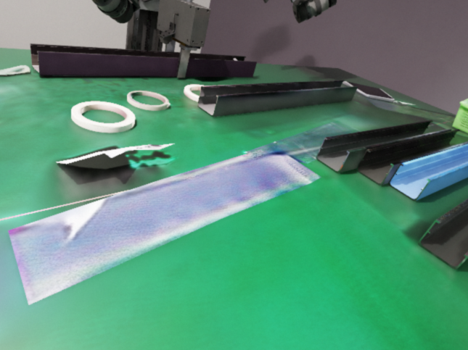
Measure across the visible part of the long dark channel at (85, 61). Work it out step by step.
True size ≈ 33.3 cm
Edges: (31, 59), (177, 67)
Size in the image = √((177 − 31)² + (67 − 59)²) = 146 px
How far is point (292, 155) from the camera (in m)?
0.649
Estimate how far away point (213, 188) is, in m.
0.496
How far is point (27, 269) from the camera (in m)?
0.316
